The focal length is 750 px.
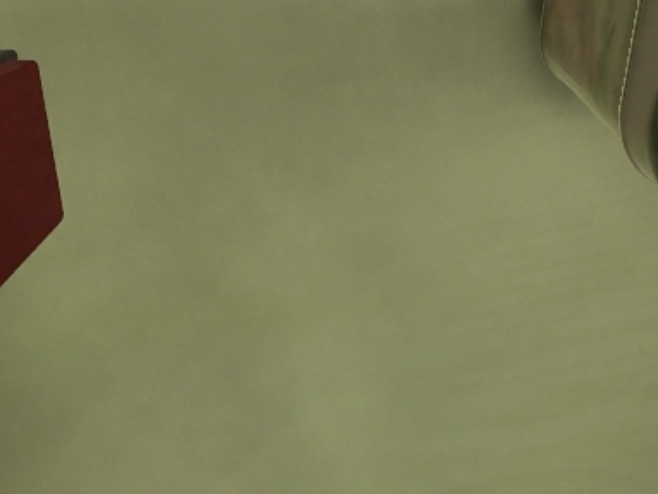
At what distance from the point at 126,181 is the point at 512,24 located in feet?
0.373

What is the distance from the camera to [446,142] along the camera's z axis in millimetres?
206

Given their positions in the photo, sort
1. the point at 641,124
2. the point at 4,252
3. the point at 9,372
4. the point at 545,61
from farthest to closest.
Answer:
the point at 9,372 → the point at 545,61 → the point at 641,124 → the point at 4,252

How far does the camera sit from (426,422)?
0.829 feet

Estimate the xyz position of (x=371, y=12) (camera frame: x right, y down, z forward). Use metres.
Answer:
(0.011, -0.061, 0.189)

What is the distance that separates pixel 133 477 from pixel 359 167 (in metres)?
0.135

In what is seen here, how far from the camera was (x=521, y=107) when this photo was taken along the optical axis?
201 mm

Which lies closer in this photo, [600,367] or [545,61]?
[545,61]

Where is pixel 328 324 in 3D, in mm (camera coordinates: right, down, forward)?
(0, 24, 234)

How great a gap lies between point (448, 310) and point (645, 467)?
0.321ft

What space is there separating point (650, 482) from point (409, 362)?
102mm

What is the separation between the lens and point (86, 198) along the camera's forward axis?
8.42 inches

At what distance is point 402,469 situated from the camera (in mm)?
262

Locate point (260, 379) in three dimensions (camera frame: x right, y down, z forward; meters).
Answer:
(-0.021, 0.042, 0.244)

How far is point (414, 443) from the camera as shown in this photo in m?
0.257

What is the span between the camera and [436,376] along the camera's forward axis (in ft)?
0.800

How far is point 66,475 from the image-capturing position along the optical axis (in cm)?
26.2

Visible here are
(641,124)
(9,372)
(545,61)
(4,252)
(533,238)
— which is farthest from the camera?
(9,372)

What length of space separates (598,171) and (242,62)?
105 millimetres

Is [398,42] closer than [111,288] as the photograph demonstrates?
Yes

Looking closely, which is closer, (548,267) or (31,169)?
(31,169)

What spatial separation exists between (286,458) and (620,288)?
0.404 ft

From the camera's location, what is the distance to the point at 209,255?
0.223 metres
